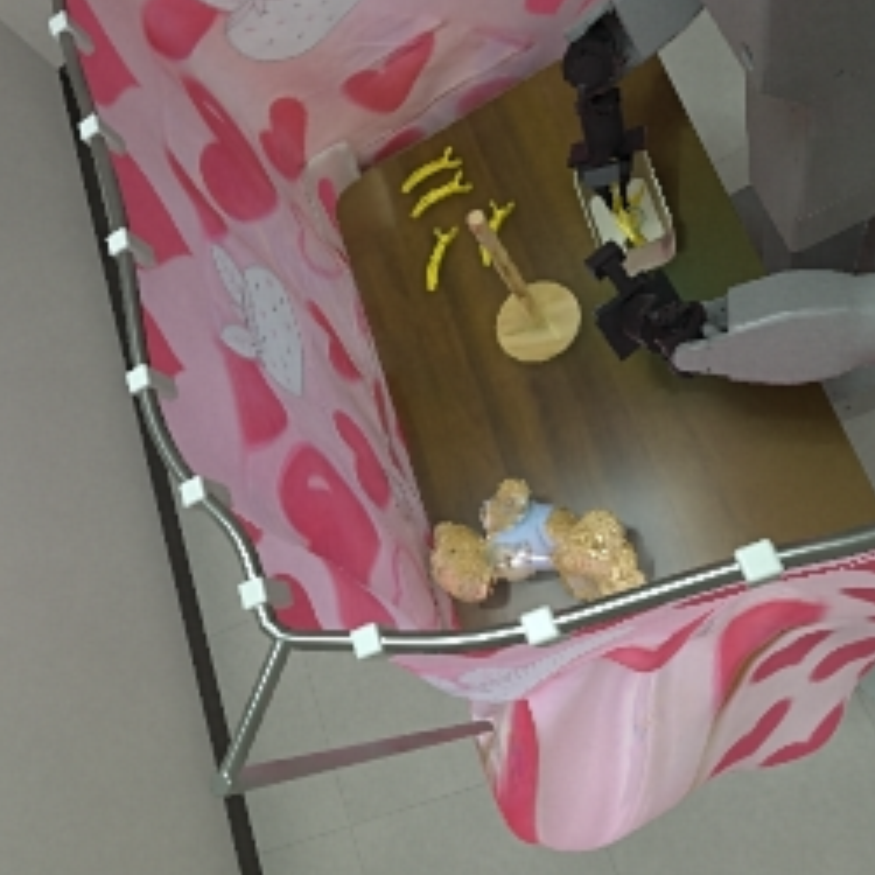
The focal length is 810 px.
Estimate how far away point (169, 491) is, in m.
2.480
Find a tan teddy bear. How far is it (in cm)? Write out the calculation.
Position in the image: (467, 554)
Endpoints: (434, 539), (626, 539)
Size in pixels = 626 - 434 = 192 px
True size ≈ 27.5 cm
Distance from the camera = focal length × true size / size in pixels = 810 × 27.5 / 192 = 116.0 cm
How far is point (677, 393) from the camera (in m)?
1.190
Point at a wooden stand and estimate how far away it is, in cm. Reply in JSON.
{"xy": [533, 330], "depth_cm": 129.3}
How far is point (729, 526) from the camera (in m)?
1.127
